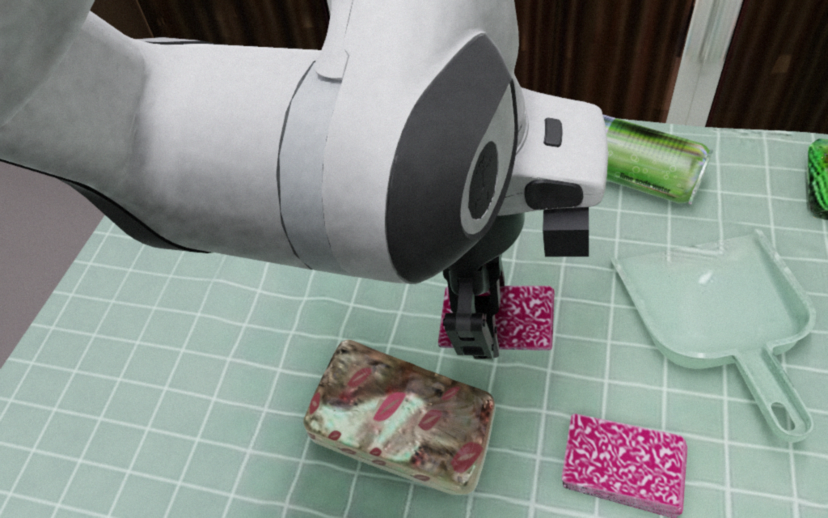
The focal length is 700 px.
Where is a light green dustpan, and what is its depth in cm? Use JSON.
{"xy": [748, 316], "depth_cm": 62.2}
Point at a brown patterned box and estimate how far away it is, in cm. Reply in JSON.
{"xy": [349, 418], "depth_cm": 56.8}
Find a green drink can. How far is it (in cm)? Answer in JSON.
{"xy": [661, 176], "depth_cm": 67.1}
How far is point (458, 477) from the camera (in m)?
0.532
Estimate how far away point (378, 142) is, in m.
0.255
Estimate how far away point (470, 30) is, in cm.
29.3
